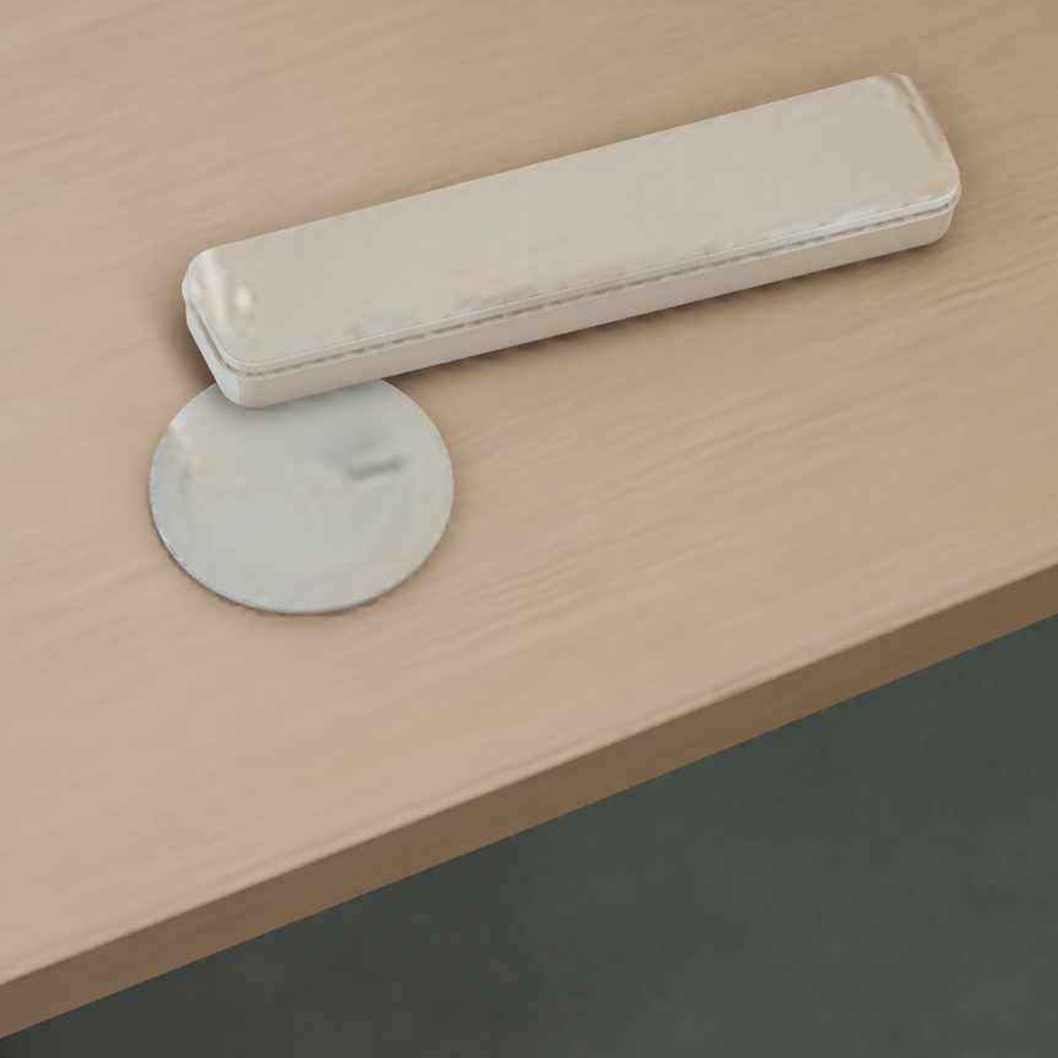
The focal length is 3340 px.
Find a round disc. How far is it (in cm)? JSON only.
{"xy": [247, 531], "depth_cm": 72.7}
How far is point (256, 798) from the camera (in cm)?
69.7
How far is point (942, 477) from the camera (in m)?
0.741
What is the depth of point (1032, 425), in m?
0.748
